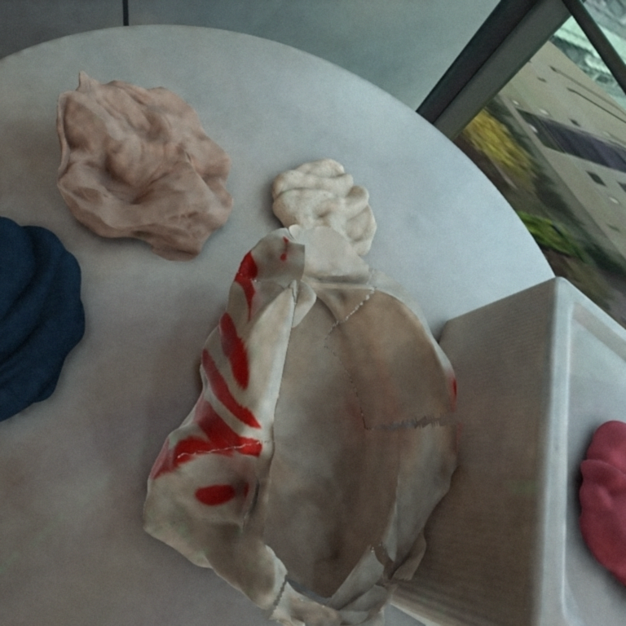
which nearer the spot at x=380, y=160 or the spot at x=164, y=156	The spot at x=164, y=156.
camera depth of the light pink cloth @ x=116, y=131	33.6 cm.
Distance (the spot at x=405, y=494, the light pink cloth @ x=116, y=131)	43.9 cm.
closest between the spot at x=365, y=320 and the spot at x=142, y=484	The spot at x=142, y=484.
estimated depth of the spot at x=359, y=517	35.3 cm.
